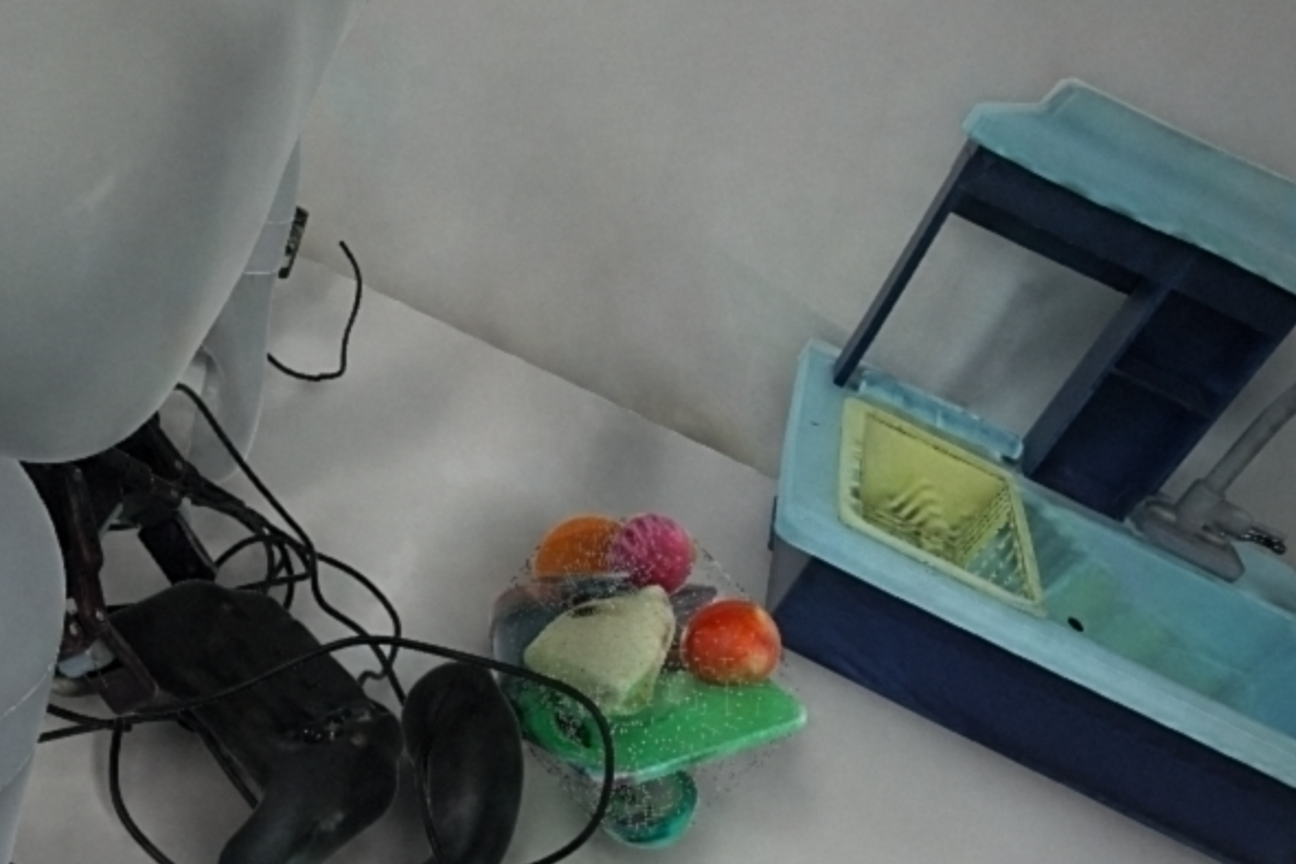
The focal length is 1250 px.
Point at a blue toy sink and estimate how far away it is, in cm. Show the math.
Location: (1220, 711)
Edges: (993, 752), (1277, 173)
Size in the image = √((1277 − 993)² + (752 − 173)²) = 645 px
Actual size ≈ 39.5 cm
Depth = focal length × actual size ÷ size in the image = 1250 × 39.5 ÷ 645 = 76.6 cm
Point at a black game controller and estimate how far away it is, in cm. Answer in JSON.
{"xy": [323, 726], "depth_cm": 51.8}
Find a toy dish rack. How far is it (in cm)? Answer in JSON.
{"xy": [924, 503], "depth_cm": 87.7}
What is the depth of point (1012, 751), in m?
0.78
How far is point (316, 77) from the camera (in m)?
0.32
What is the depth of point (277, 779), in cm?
50.2
